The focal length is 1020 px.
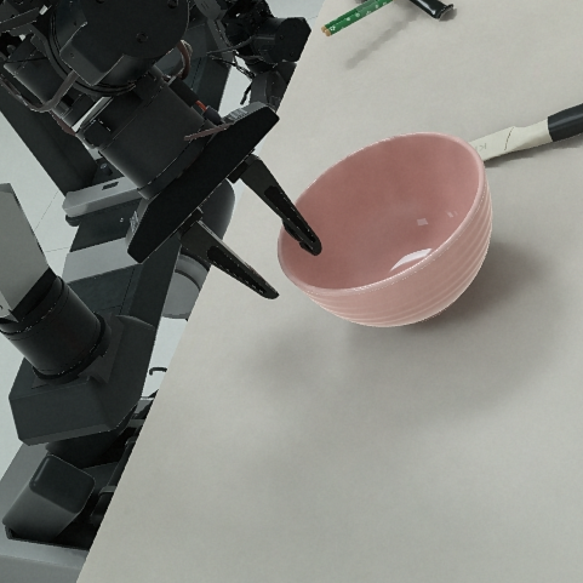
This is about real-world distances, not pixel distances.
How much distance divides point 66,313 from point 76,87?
48.7 centimetres

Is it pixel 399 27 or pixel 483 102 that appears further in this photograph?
pixel 399 27

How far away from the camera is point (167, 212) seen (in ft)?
1.949

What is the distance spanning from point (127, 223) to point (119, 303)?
0.441 ft

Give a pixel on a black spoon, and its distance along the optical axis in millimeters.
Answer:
(432, 6), 925 millimeters

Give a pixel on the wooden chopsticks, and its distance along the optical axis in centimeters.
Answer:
(342,22), 92.9 centimeters

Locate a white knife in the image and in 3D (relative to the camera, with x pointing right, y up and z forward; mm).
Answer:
(521, 138), at (164, 109, 727)

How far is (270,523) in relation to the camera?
0.610 meters

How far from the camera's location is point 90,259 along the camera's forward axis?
1230 mm

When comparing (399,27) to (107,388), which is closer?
(399,27)

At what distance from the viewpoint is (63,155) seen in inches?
50.56

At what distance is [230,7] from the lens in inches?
53.49

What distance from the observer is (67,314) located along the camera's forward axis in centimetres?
100.5

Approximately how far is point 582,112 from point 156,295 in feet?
1.974

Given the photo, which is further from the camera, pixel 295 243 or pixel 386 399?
pixel 295 243

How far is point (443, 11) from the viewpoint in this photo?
0.906 meters

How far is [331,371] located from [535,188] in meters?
0.190

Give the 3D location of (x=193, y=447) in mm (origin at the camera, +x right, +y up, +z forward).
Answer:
(-66, -105, 687)

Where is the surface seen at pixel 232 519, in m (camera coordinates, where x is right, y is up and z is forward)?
(-0.037, -0.140, 0.626)

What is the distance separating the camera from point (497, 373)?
60.4 cm

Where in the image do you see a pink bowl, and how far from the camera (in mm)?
[387,255], 707 mm
